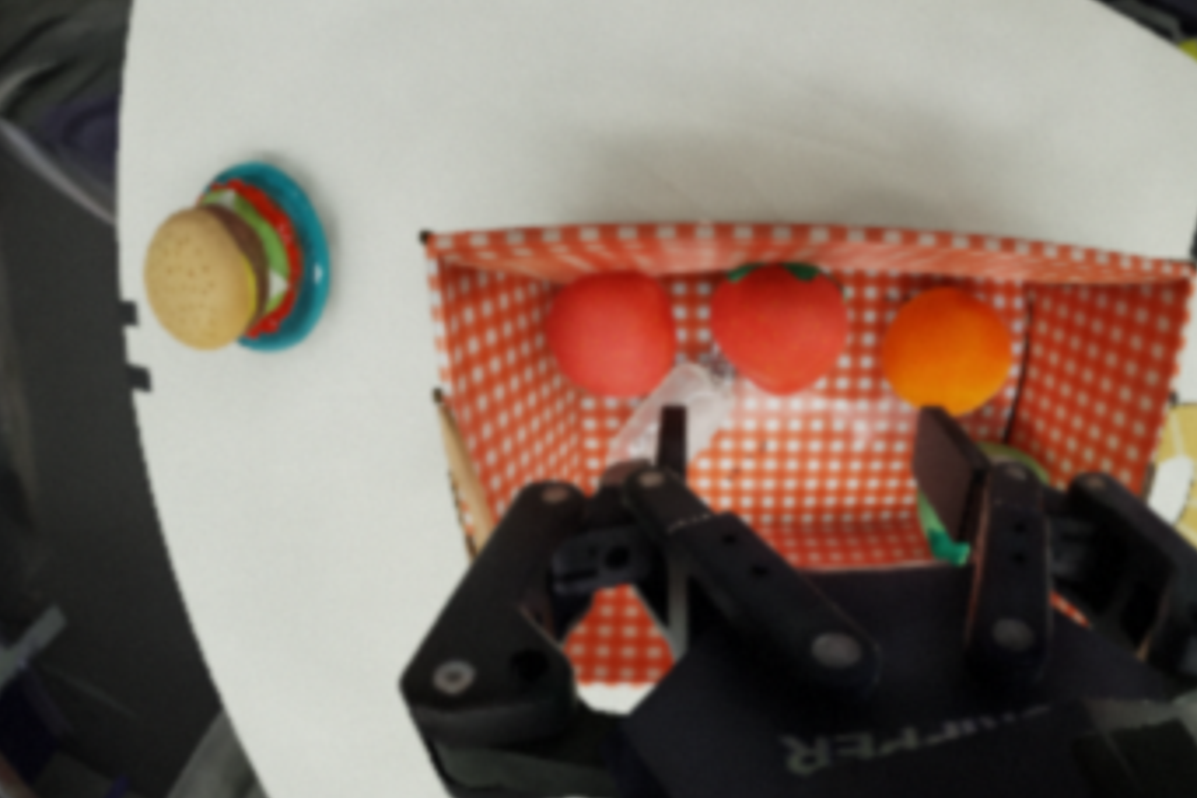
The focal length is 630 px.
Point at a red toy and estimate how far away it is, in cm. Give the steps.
Position in the image: (757, 323)
Edges: (711, 329), (850, 329)
Apparent size = 850 - 711 = 139 px
Physical size ≈ 5.1 cm
Distance from the camera = focal length * physical size / apparent size = 630 * 5.1 / 139 = 23.1 cm
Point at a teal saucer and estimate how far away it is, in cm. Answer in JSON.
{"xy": [316, 253], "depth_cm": 25.7}
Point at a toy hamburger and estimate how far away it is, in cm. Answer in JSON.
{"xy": [239, 236], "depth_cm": 22.1}
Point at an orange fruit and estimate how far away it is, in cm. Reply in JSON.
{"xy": [929, 348], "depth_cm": 23.0}
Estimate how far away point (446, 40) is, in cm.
23.2
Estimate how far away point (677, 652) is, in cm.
11.1
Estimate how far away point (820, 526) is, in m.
0.314
